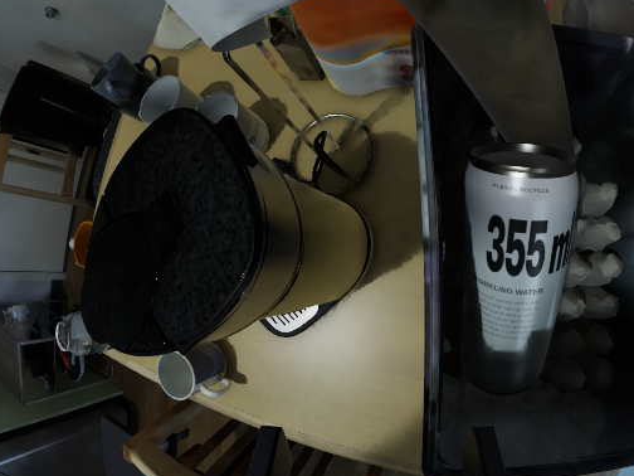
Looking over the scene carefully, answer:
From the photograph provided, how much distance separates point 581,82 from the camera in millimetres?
158

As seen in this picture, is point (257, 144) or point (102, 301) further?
point (257, 144)

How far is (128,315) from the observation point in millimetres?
234

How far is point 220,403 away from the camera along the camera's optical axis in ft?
1.817

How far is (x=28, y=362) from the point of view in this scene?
4.074ft

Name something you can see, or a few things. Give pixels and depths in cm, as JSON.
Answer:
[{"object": "grey mug", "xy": [117, 85], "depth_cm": 55.4}, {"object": "cup", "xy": [189, 378], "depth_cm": 54.4}, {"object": "metal paper towel holder", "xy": [273, 107], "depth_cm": 34.4}, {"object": "coffee maker", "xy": [194, 248], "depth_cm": 21.4}, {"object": "drink can", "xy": [532, 237], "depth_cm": 13.2}]

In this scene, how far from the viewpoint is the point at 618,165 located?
0.168 m

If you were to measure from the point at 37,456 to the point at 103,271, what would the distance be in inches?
56.71

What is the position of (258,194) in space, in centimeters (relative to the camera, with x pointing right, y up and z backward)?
(-3.5, 2.6, -20.5)

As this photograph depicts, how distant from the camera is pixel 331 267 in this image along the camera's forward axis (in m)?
0.339

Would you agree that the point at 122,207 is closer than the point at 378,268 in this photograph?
Yes

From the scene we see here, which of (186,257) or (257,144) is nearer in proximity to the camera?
(186,257)

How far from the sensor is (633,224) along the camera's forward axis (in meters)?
0.153

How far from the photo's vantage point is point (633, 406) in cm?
13.0

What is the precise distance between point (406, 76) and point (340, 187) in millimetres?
197

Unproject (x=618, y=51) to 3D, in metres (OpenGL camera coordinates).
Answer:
(0.151, 0.106, -0.118)

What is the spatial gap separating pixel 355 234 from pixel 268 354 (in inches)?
9.86

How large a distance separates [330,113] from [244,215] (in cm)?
38.8
